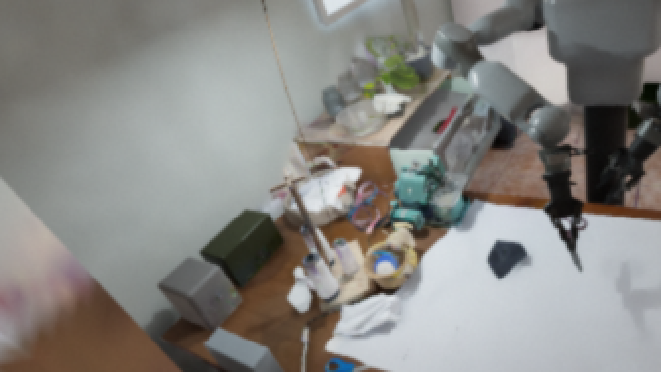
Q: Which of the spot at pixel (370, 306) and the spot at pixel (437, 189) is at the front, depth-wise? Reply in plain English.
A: For the spot at pixel (370, 306) versus the spot at pixel (437, 189), closer to the camera is the spot at pixel (370, 306).
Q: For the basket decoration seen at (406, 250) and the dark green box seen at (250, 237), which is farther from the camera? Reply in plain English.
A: As for the basket decoration seen at (406, 250) and the dark green box seen at (250, 237), the farther away is the dark green box.
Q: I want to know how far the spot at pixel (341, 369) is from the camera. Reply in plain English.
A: The z-distance from the camera to the spot at pixel (341, 369) is 1.11 meters.
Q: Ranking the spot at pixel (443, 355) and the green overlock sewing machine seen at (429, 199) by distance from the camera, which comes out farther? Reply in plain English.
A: Of the spot at pixel (443, 355) and the green overlock sewing machine seen at (429, 199), the one sitting further away is the green overlock sewing machine seen at (429, 199).
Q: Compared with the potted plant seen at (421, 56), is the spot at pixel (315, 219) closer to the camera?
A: Yep
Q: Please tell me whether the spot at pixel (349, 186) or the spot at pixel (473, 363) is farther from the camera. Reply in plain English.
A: Of the spot at pixel (349, 186) and the spot at pixel (473, 363), the one with the larger depth is the spot at pixel (349, 186).
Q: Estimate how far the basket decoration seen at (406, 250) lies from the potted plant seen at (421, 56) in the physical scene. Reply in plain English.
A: A string stretched from the potted plant seen at (421, 56) to the basket decoration seen at (406, 250) would measure 1.12 meters.
